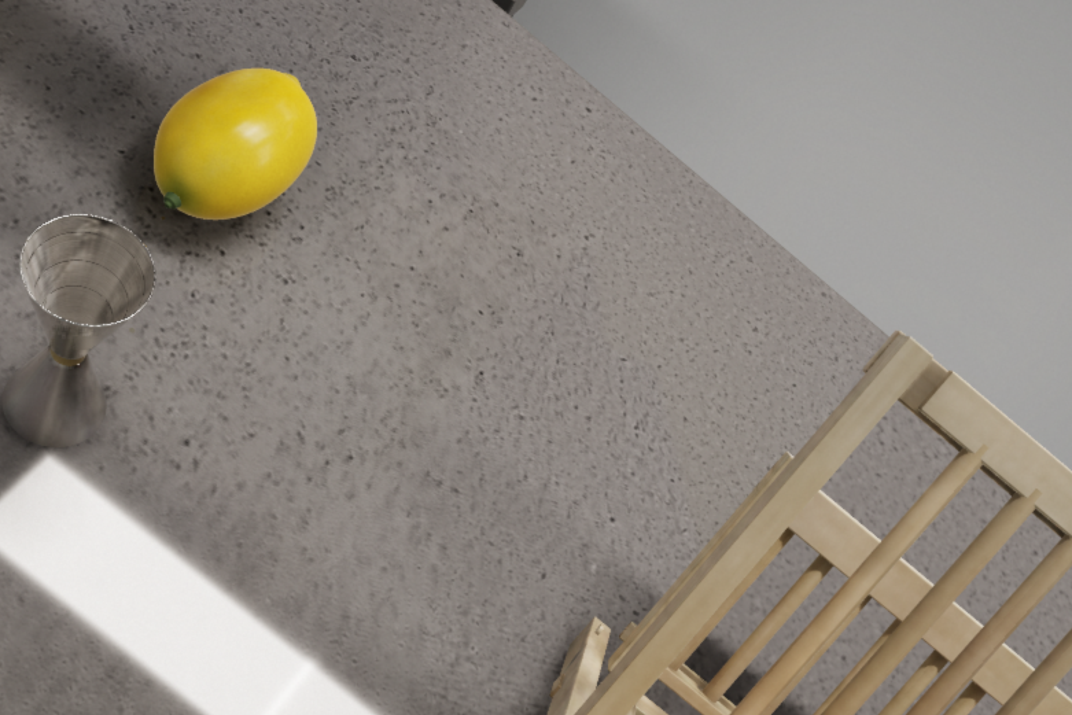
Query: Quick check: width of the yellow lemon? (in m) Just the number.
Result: 0.077
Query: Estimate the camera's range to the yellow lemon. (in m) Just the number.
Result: 0.644
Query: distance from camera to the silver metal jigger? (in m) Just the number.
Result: 0.596
